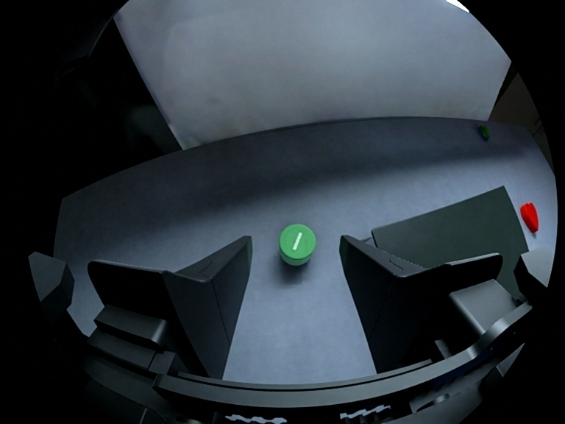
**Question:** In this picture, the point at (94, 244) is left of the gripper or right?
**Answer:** left

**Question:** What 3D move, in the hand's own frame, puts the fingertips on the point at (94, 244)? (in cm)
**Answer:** 24.1 centimeters left, then 4.5 centimeters down, then 5.8 centimeters forward

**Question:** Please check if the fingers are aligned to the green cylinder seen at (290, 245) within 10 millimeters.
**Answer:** no

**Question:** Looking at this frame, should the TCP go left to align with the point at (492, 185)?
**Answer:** no

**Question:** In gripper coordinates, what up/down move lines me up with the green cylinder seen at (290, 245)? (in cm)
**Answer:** 2.1 centimeters down

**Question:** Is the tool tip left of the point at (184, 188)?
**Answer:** no

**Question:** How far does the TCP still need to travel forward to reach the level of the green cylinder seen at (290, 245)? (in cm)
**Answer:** approximately 3.9 centimeters

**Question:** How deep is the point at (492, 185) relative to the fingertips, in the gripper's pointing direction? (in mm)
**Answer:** approximately 117 millimeters

